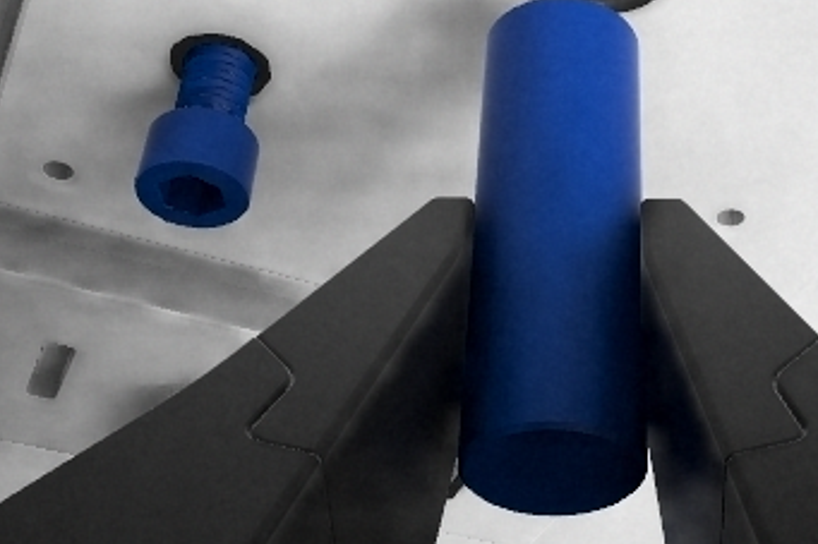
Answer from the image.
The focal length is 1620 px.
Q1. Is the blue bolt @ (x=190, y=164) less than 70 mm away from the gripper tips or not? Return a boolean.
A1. True

